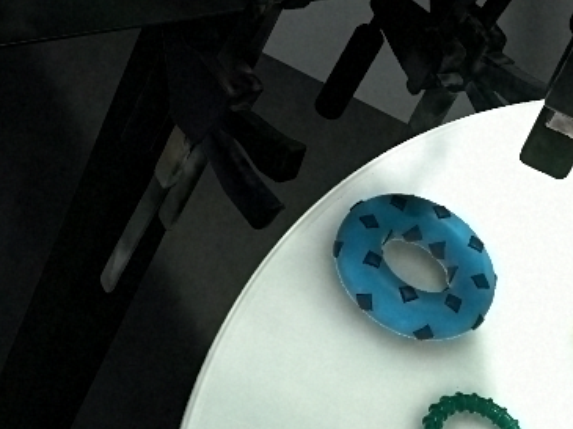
farther from lens, the spot at pixel [154, 206] or the blue thick ring at [470, 302]: spot at pixel [154, 206]
the spot at pixel [25, 377] minus the spot at pixel [3, 18] depth (millimetres): 606
the blue thick ring at [470, 302]–the spot at pixel [25, 377] distance (millimetres): 749
the spot at pixel [435, 282] z-depth (millimetres): 938
the spot at pixel [187, 337]–the spot at pixel [3, 18] distance (millimetres): 1306
